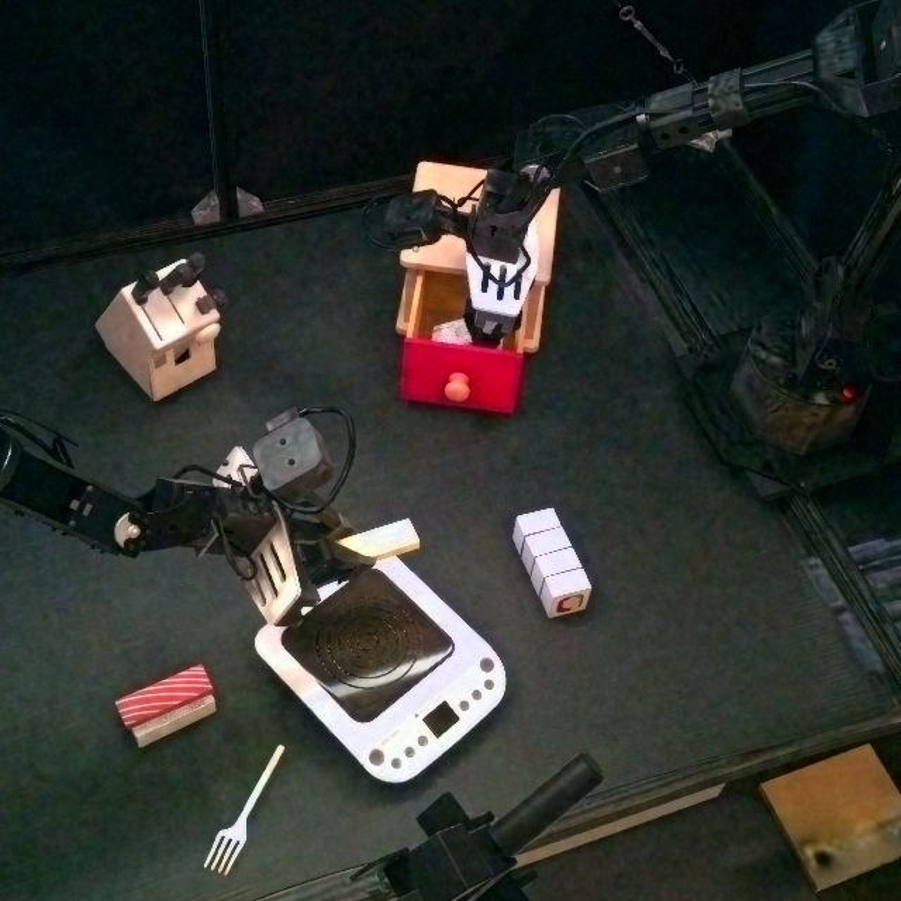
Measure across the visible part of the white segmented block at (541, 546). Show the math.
Real size ≈ 4.9 cm
Edge pixels: (522, 560), (564, 531)
Size in the image = √((564 - 522)² + (560 - 531)²) = 51 px
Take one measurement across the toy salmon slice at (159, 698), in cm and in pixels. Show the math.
Real size ≈ 7.5 cm
Edge pixels: (121, 715), (208, 678)
Size in the image = √((208 - 121)² + (715 - 678)²) = 95 px
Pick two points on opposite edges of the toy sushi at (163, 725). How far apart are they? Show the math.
Real size ≈ 7.0 cm
Edge pixels: (133, 739), (214, 702)
Size in the image = √((214 - 133)² + (739 - 702)²) = 89 px
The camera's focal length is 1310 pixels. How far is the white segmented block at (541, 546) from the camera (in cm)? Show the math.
Distance from the camera = focal length · real size / size in the image = 1310 · 4.9 / 51 = 125.9 cm
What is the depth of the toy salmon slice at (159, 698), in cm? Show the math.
Distance from the camera = focal length · real size / size in the image = 1310 · 7.5 / 95 = 103.4 cm
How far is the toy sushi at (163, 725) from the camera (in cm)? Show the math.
Distance from the camera = focal length · real size / size in the image = 1310 · 7.0 / 89 = 103.0 cm
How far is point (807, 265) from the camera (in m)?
1.462
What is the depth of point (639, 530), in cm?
125.3
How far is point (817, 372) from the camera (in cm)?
121.1
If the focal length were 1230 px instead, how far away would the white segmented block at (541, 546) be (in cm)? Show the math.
Distance from the camera = focal length · real size / size in the image = 1230 · 4.9 / 51 = 118.2 cm
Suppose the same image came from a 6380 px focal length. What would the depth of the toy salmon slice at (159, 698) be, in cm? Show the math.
Distance from the camera = focal length · real size / size in the image = 6380 · 7.5 / 95 = 503.7 cm
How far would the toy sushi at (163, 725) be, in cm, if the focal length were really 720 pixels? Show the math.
Distance from the camera = focal length · real size / size in the image = 720 · 7.0 / 89 = 56.6 cm
